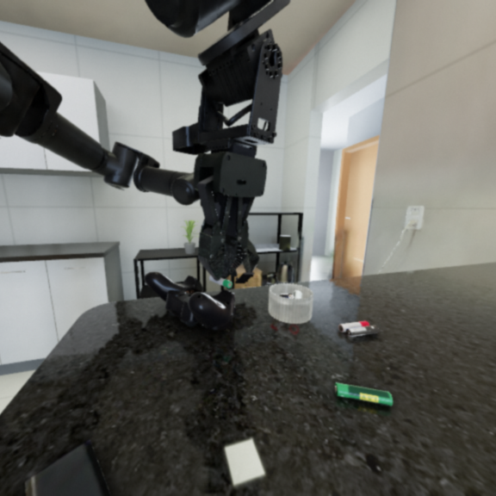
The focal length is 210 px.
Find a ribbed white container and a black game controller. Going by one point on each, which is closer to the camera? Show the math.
Ribbed white container: at (288, 308), depth: about 30.9 cm
Black game controller: at (205, 312), depth: about 24.8 cm
Depths: 24.8 < 30.9
Answer: black game controller
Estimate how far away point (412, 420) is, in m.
0.17
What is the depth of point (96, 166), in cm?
58.3
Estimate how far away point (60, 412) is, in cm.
17.6
